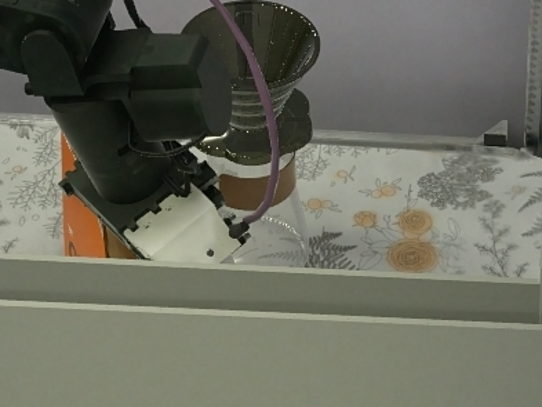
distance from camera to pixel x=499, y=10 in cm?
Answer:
about 264 cm
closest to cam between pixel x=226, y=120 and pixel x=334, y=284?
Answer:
pixel x=334, y=284
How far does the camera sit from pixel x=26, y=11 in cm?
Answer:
about 216 cm
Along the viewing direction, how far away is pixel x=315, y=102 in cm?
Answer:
about 273 cm
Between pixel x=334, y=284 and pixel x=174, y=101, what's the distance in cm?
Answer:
about 101 cm
